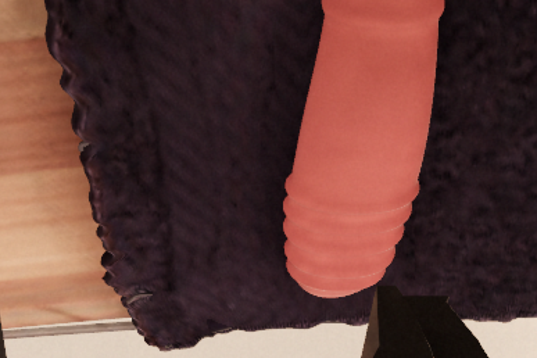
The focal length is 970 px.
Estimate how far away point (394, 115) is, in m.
0.156
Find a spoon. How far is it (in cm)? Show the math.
Location: (344, 113)
Opposite edges: (300, 134), (423, 154)
Apparent size = √((423 - 300)² + (154 - 134)²) = 125 px
Real size ≈ 2.1 cm
Distance = focal length × real size / apparent size = 970 × 2.1 / 125 = 16.3 cm
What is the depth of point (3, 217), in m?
0.198
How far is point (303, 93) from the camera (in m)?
0.168
